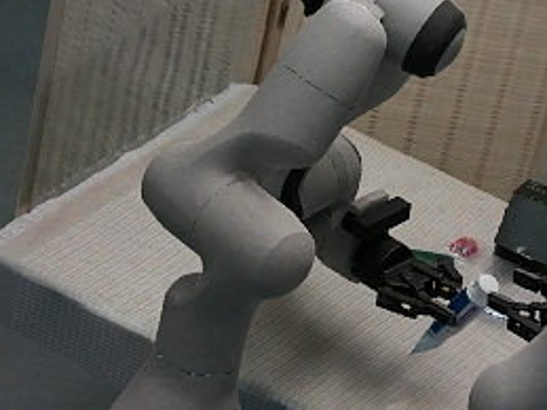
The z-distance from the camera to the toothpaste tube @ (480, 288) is 3.4 meters.
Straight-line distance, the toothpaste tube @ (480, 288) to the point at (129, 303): 0.5 meters.
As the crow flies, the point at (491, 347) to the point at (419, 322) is 0.1 meters.
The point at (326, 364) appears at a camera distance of 3.6 meters.
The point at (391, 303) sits 3.5 meters from the camera.
